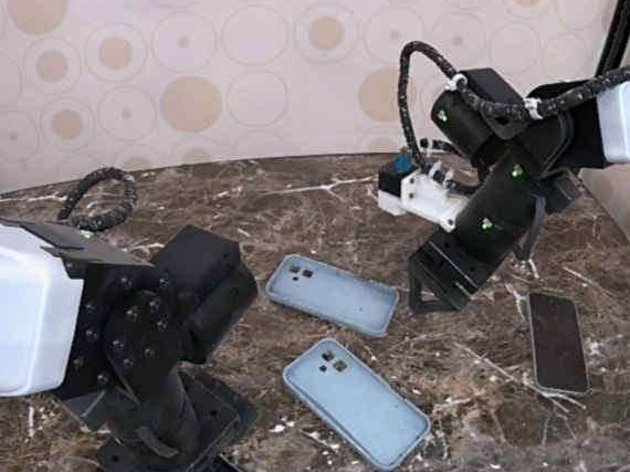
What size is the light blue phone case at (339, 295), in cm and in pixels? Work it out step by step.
Physical size ≈ 15.2 cm
Opposite edges: (275, 272), (392, 315)
Size in the image = √((392 − 275)² + (315 − 272)²) = 125 px
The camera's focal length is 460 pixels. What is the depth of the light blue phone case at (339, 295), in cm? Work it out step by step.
Distance from the camera = focal length × physical size / size in the image = 460 × 15.2 / 125 = 55.9 cm
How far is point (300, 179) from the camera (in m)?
0.71
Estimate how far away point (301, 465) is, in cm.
41.1
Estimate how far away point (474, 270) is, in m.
0.39
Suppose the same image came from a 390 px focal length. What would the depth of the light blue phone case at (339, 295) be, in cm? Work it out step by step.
Distance from the camera = focal length × physical size / size in the image = 390 × 15.2 / 125 = 47.4 cm
